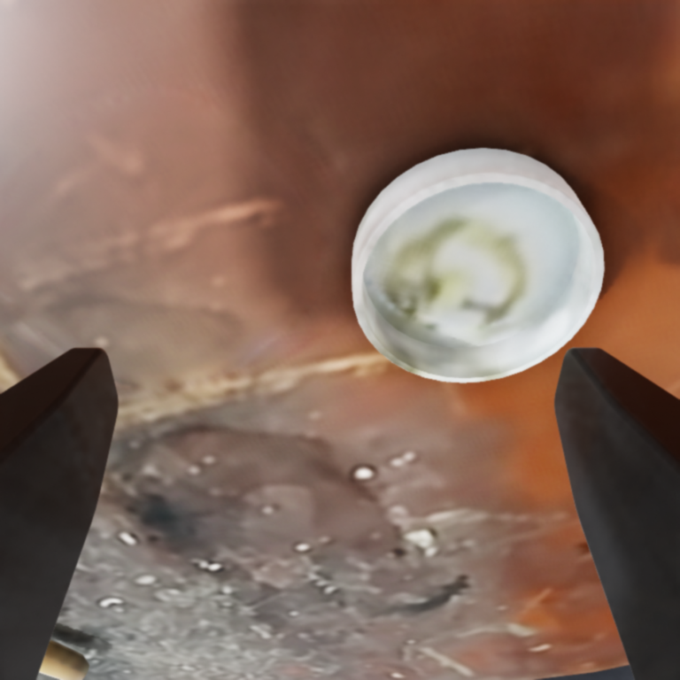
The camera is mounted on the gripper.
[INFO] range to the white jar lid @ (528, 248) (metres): 0.111
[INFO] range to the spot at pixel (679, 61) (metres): 0.095
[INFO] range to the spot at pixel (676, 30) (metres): 0.092
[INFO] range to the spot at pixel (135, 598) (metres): 0.183
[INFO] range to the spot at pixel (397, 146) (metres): 0.103
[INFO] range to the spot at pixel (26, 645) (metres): 0.070
